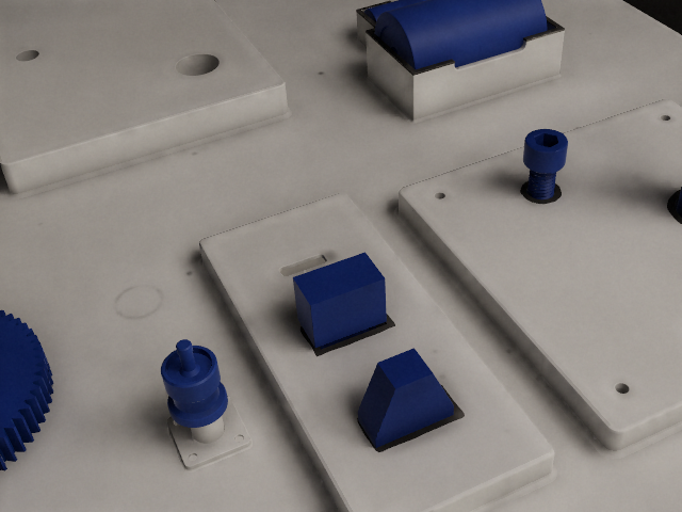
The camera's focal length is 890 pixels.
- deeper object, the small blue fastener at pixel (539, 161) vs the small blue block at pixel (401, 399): The small blue fastener
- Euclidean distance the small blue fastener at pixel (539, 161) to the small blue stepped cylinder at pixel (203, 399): 12.6 centimeters
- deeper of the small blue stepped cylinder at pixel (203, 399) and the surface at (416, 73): The surface at (416, 73)
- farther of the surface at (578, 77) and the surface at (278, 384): The surface at (578, 77)
